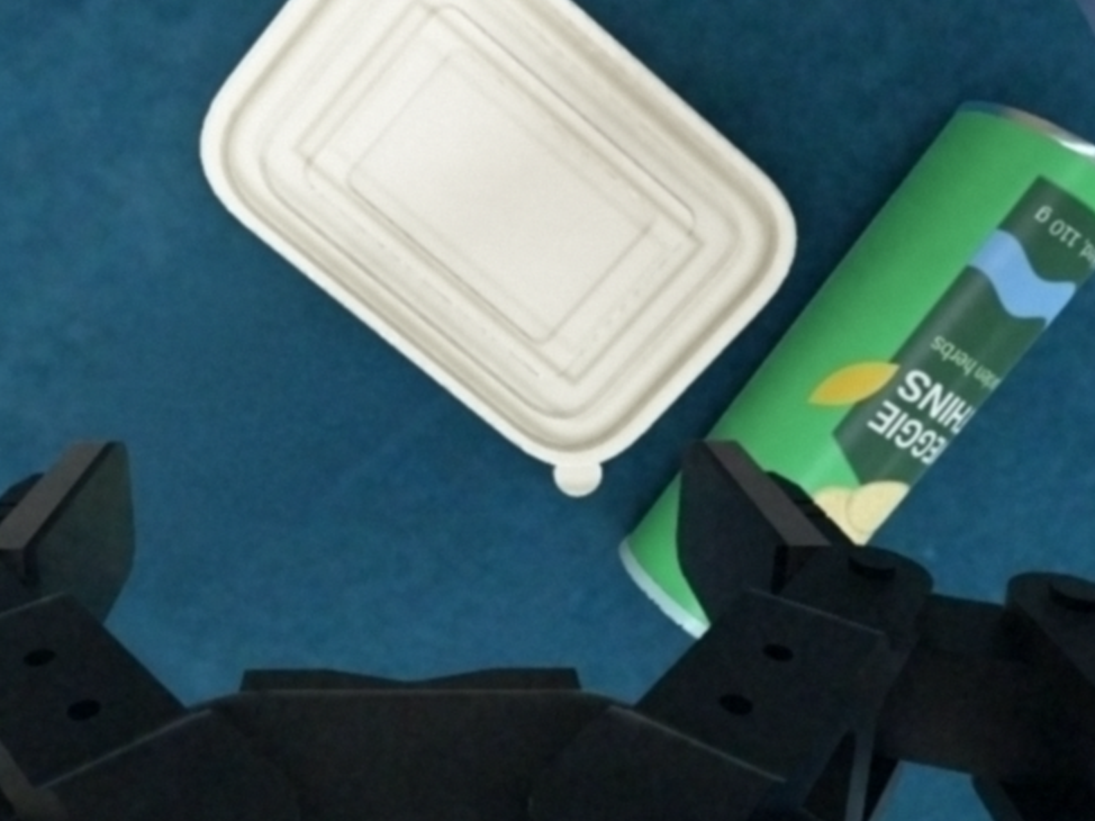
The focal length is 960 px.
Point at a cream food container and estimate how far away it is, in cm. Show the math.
Pixel: (533, 184)
Opposite edges: (286, 3), (700, 373)
Size in the image = √((700 - 286)² + (373 - 3)²) = 555 px
Real size ≈ 18.5 cm
Distance = focal length · real size / size in the image = 960 · 18.5 / 555 = 32.0 cm
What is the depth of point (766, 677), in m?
0.077
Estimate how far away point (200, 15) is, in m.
0.349
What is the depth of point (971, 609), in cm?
10.6
